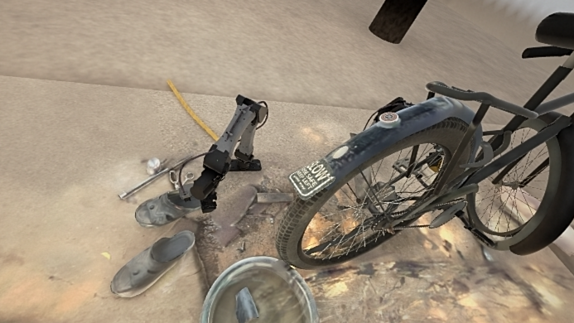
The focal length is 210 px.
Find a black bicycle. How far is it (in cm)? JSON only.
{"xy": [461, 144], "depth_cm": 51.7}
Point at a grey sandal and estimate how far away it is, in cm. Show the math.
Pixel: (158, 253)
Edge pixels: (142, 250), (162, 274)
Apparent size = sqrt((162 - 142)**2 + (274 - 250)**2) = 31 px
Physical size ~ 10.7 cm
Depth = focal length * physical size / apparent size = 210 * 10.7 / 31 = 72.5 cm
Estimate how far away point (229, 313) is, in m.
0.73
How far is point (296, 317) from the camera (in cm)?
76.7
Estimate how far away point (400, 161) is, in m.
0.95
